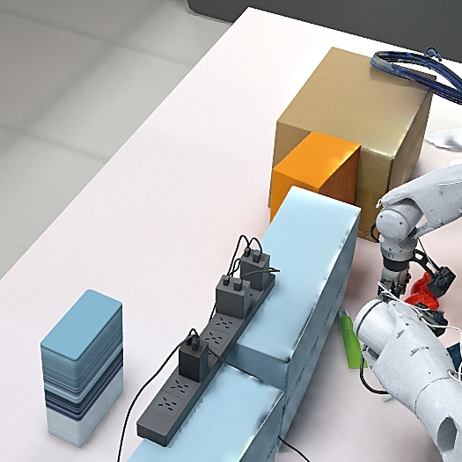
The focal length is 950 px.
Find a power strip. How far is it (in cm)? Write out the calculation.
Position in the image: (165, 406)
Edge pixels: (162, 385), (193, 406)
Span in the image = √((193 − 162)² + (406 − 385)²) = 37 px
Physical span ≈ 6.2 cm
Distance from the camera = focal length × physical span / span in the image = 950 × 6.2 / 37 = 159.2 cm
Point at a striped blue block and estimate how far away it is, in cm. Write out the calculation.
Position in the image: (74, 411)
Edge pixels: (81, 295), (83, 446)
Span in the image = √((83 − 81)² + (446 − 295)²) = 151 px
Physical span ≈ 29.6 cm
Distance from the camera = focal length × physical span / span in the image = 950 × 29.6 / 151 = 186.2 cm
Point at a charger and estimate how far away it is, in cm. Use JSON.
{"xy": [236, 294], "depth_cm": 170.4}
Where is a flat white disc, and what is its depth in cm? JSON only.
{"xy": [455, 137], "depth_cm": 274.5}
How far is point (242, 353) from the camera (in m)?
1.736
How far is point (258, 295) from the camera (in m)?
1.789
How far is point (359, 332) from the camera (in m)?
1.560
